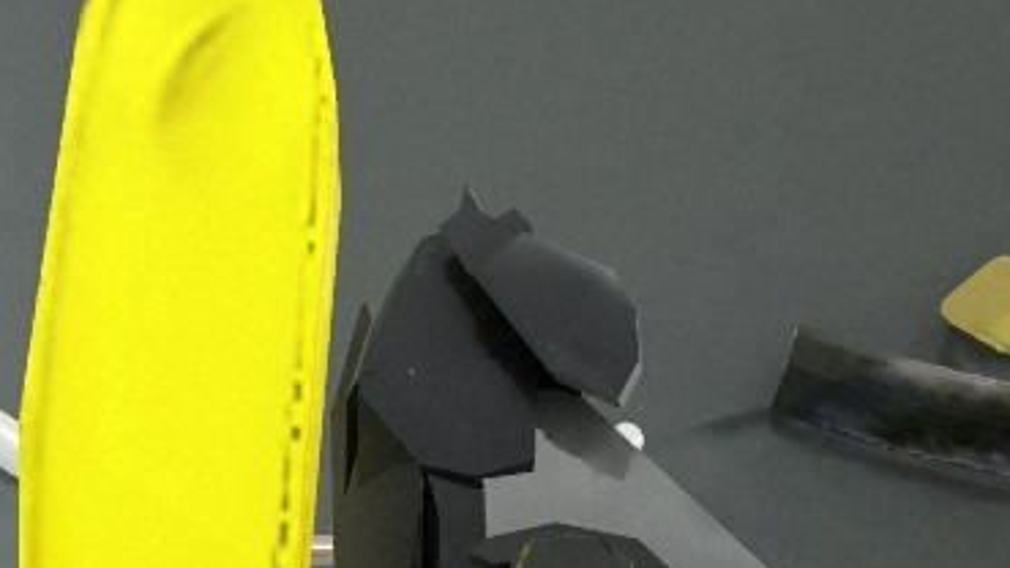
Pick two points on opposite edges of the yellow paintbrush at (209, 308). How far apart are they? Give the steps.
True size ≈ 1.8 cm
Endpoints: (38, 294), (329, 318)
Apparent size = sqrt((329 - 38)^2 + (318 - 294)^2) = 292 px
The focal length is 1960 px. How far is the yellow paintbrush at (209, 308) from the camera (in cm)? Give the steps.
Depth = focal length * true size / apparent size = 1960 * 1.8 / 292 = 12.1 cm
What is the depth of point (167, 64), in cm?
13.0
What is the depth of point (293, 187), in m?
0.127
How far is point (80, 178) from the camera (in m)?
0.125
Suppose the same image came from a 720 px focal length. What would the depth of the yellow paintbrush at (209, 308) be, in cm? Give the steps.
Depth = focal length * true size / apparent size = 720 * 1.8 / 292 = 4.4 cm
